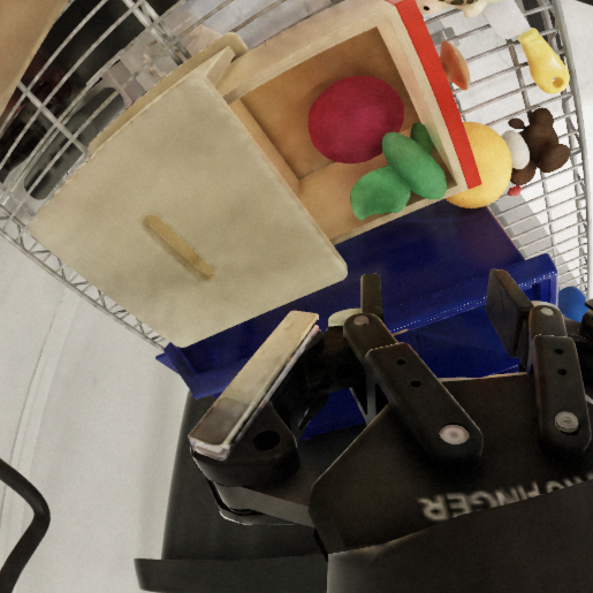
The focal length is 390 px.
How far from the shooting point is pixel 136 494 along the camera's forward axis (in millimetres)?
864

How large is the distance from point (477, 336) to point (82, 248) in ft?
1.072

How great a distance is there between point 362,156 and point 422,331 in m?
0.207

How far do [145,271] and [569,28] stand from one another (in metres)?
1.176

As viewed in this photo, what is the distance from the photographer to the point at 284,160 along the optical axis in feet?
0.939

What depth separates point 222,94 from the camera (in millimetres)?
168

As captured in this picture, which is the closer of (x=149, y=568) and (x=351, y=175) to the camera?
(x=351, y=175)

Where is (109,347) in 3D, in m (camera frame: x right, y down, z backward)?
(-0.525, 0.136, -1.011)

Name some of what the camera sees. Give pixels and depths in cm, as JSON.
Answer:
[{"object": "yellow knife", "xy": [536, 52], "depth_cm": 20.2}, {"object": "dark brown plush toy", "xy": [531, 156], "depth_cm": 25.8}]

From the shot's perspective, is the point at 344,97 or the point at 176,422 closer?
the point at 344,97

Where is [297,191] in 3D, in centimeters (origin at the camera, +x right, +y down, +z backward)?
(0.0, -7.8, -28.7)

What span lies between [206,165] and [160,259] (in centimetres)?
7.3

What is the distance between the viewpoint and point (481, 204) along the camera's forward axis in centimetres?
25.7

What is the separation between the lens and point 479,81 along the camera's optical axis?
239 millimetres

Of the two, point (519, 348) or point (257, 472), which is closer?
point (257, 472)

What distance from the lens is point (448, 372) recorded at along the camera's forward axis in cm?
33.0

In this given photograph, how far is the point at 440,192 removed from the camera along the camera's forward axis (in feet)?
0.659

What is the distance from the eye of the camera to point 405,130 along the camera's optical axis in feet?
0.864
